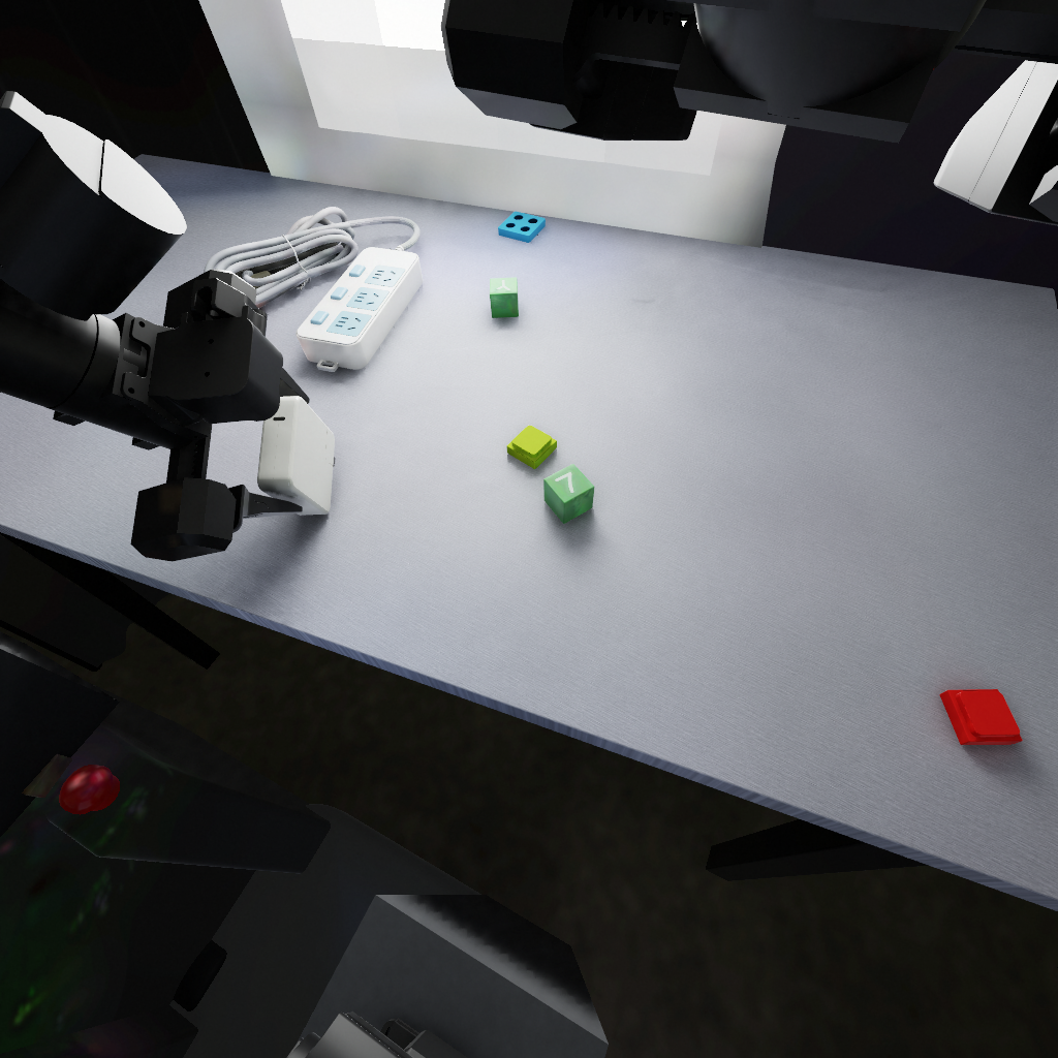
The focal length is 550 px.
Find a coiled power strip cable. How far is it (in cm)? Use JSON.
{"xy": [283, 268], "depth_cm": 63.6}
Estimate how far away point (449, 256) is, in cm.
66.3
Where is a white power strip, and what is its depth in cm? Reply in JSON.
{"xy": [331, 335], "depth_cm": 53.6}
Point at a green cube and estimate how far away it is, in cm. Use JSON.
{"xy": [578, 496], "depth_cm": 42.2}
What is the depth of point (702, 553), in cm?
42.2
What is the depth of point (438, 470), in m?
0.477
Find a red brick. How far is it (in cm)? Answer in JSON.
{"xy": [985, 715], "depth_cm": 33.6}
